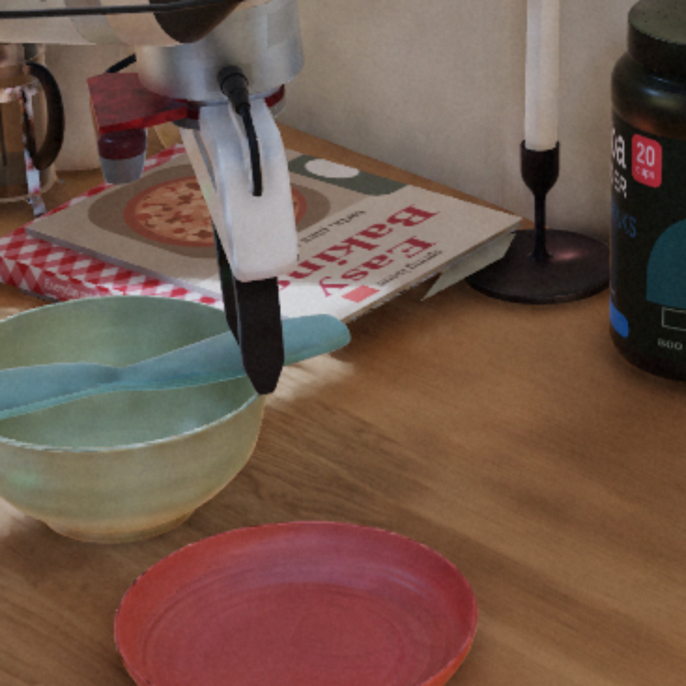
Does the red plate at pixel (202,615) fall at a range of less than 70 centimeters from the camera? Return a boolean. False
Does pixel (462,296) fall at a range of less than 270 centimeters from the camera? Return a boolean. True
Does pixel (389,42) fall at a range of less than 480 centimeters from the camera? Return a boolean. True
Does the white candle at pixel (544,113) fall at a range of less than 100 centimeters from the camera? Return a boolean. False
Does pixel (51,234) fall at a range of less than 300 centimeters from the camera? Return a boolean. True
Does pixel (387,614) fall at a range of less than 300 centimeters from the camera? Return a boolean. True
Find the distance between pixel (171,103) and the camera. About 138 centimeters.
